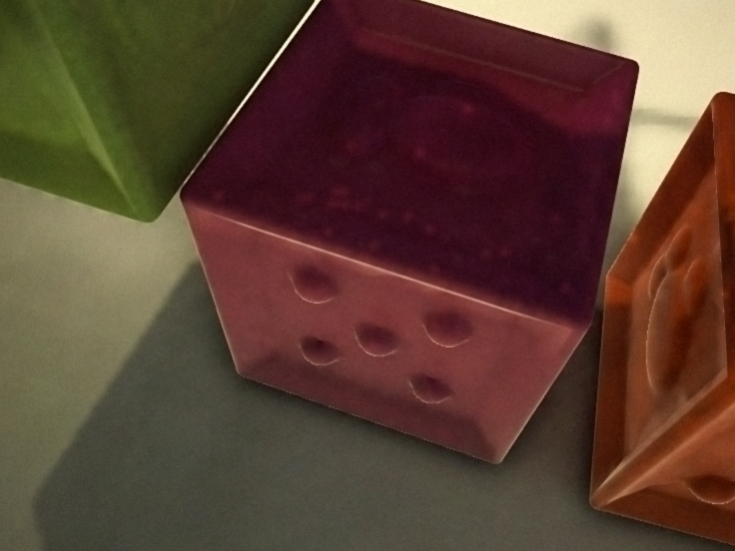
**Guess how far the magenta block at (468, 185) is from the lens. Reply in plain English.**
88 mm.

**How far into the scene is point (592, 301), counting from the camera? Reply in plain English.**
74 mm.

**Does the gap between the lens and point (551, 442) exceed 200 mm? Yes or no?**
no

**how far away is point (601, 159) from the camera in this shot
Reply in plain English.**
Close to 88 mm.

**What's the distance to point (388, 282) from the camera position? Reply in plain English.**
Looks like 86 mm.

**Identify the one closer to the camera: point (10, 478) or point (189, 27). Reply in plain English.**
It looks like point (189, 27) is nearer.

